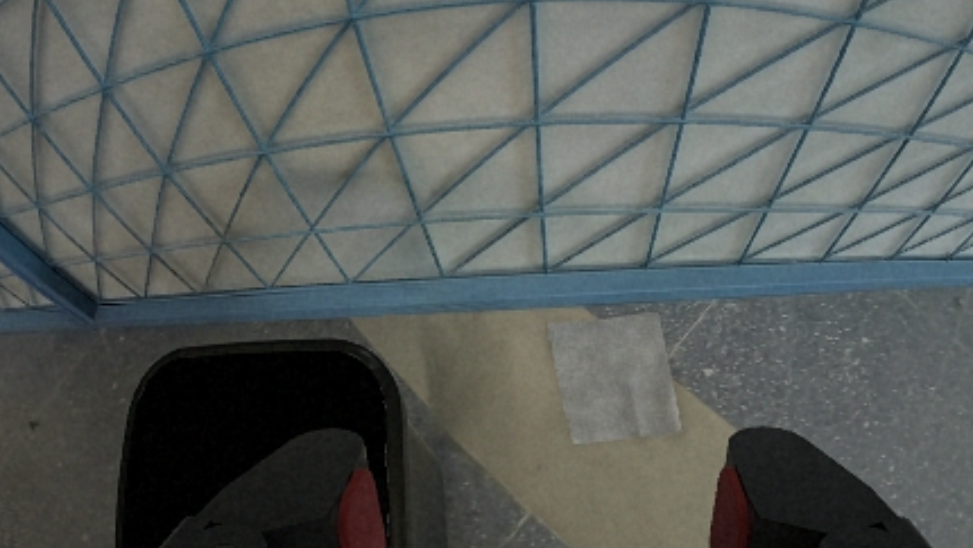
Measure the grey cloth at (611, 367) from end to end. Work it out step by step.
Physical size ≈ 13.3 cm
Endpoints: (603, 319), (625, 439)
Apparent size = √((625 − 603)² + (439 − 319)²) = 122 px
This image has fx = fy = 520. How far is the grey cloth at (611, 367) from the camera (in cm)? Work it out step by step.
Depth = focal length × physical size / apparent size = 520 × 13.3 / 122 = 56.7 cm
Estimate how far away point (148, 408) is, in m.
0.284
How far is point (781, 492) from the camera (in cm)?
11.2
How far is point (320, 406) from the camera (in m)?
0.376
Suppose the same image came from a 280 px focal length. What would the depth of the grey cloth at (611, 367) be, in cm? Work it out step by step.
Depth = focal length × physical size / apparent size = 280 × 13.3 / 122 = 30.5 cm
